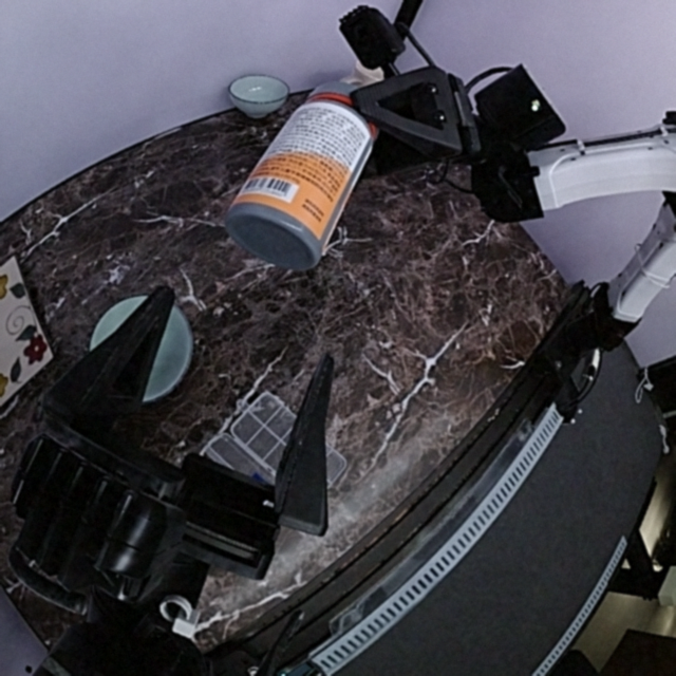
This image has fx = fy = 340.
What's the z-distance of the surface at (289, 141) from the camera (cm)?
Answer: 15.1
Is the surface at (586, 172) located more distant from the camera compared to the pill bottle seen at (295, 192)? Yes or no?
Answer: yes
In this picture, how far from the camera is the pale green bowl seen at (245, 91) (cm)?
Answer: 53.9
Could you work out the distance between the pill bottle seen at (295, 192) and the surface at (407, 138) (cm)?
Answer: 9.6
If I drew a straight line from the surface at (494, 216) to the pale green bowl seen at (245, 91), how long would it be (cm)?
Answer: 54.8
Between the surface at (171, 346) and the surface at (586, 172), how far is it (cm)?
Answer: 48.2
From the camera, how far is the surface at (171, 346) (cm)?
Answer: 36.7
